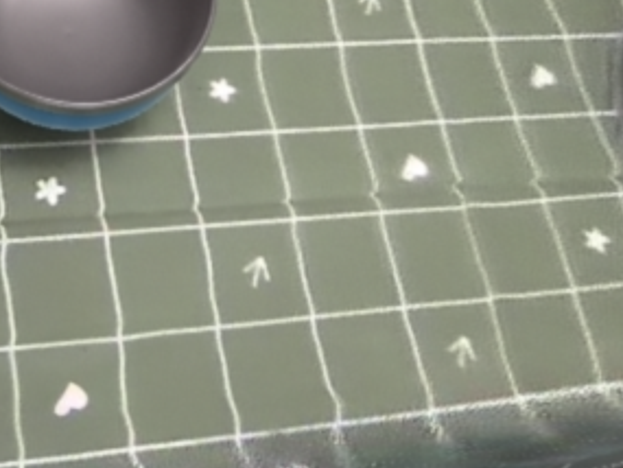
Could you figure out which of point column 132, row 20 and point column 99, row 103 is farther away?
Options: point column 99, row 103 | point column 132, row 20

point column 132, row 20

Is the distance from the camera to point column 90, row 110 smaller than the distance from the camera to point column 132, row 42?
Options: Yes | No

Yes

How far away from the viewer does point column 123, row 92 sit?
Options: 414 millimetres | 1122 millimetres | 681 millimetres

414 millimetres

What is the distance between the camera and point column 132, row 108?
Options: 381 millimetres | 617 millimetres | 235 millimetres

381 millimetres

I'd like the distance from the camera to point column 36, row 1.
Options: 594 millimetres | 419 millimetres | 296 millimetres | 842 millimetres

419 millimetres

